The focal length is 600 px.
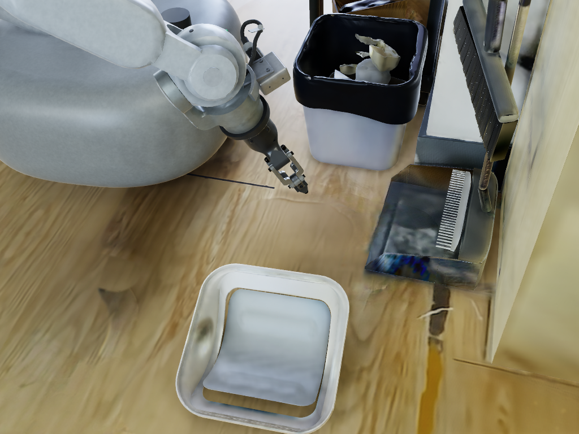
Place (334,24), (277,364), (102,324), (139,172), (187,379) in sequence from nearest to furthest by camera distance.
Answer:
1. (187,379)
2. (277,364)
3. (102,324)
4. (139,172)
5. (334,24)

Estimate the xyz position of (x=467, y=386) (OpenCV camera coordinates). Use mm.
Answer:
(283, 269, 948)

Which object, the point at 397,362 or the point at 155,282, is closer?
the point at 397,362

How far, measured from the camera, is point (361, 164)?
1290 millimetres

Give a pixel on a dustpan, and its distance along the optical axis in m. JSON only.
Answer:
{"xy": [415, 241], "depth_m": 1.151}

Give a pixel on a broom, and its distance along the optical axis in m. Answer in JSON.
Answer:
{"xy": [475, 22], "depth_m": 0.877}

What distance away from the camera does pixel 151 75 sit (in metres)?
1.118

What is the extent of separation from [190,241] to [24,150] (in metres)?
0.371

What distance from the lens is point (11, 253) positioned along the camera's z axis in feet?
3.894

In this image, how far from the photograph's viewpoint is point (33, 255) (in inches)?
46.49

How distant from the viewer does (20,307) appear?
109.7 centimetres

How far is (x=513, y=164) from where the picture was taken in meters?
1.099

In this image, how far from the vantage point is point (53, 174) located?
1208mm

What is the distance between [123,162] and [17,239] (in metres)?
0.283

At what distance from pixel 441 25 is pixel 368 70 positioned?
0.369m

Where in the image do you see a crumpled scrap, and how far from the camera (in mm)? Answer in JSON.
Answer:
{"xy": [370, 67], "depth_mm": 1222}

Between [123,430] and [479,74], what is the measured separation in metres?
0.762

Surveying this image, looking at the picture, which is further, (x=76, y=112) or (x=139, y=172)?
(x=139, y=172)

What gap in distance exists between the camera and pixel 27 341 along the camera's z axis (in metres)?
1.046

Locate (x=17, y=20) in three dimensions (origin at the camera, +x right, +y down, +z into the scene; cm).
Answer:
(-55.0, -39.8, 120.8)
